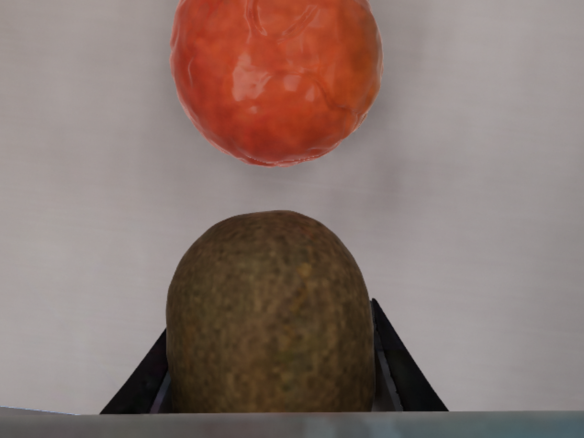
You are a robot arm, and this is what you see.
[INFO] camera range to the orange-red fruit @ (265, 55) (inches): 5.1
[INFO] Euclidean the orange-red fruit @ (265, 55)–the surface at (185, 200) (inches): 4.1
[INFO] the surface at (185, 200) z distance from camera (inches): 8.5
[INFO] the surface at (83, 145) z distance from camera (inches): 8.2
